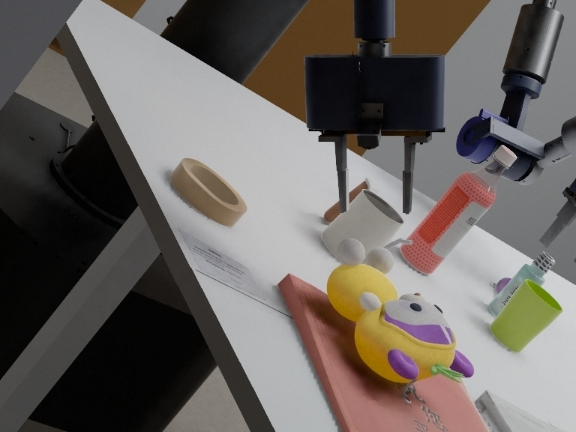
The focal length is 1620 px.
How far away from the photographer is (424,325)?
181.2cm

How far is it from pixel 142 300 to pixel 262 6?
0.508m

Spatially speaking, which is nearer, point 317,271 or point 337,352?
point 337,352

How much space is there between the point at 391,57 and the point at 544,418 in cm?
64.3

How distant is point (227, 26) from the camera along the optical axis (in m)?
2.616

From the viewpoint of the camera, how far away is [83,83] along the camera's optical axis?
2.112 meters

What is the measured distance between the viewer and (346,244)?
1.852 metres

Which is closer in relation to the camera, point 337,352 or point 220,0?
point 337,352

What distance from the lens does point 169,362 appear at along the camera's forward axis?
105.36 inches

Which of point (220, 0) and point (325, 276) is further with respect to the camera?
point (220, 0)

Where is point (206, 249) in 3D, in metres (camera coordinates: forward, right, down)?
(1.835, -0.092, 0.038)

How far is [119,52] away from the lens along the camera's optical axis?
7.483ft

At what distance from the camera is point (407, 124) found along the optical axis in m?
1.826

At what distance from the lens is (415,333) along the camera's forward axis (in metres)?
1.800

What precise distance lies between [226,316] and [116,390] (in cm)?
99.5

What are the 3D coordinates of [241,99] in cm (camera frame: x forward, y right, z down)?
(253.5, -7.3, -18.2)

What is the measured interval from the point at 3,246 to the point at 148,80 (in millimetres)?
391

